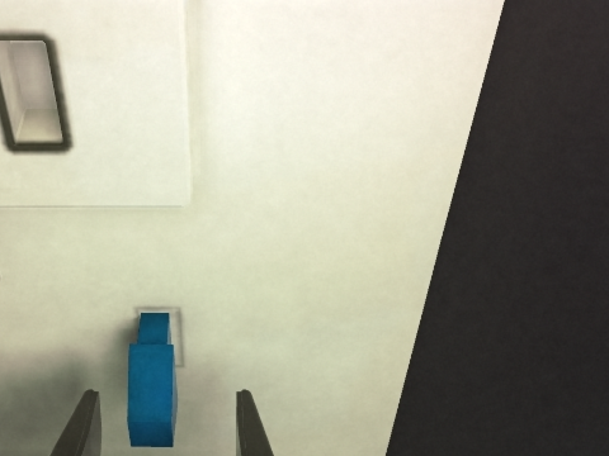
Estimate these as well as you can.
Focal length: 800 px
(1) In the wrist view, how should the gripper be shifted to sit in line with pixel <514, 260>? Spell it out.
Solution: right eight centimetres, up three centimetres
(2) Robot self-check: advance 3.6 centimetres in gripper direction; still short of pixel <514, 260>? Return a boolean.
Solution: false
(3) camera to pixel <197, 352> distance pls
Spell it out.
Solution: nineteen centimetres
(4) Pixel <144, 251> is how far from the camera? Spell it out.
Solution: seventeen centimetres
(5) Check whether the end effector's approach axis comes within 2 centimetres of pixel <144, 251>. Return a boolean.
Solution: false
